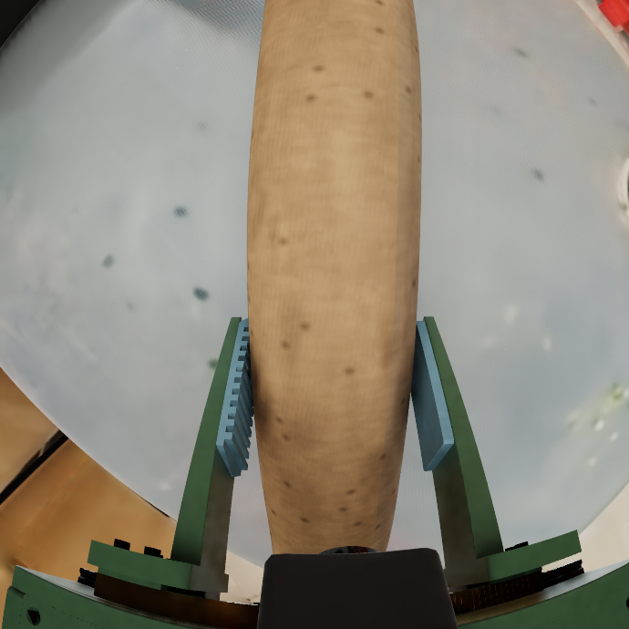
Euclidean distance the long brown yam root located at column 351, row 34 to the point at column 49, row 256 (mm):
252
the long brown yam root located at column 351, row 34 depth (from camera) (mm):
74
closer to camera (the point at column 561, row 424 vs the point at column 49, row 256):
point at column 49, row 256
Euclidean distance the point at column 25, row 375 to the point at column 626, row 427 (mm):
590
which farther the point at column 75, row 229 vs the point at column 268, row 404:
point at column 75, row 229
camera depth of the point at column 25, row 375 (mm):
233
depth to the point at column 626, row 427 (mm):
260
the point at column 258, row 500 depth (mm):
260
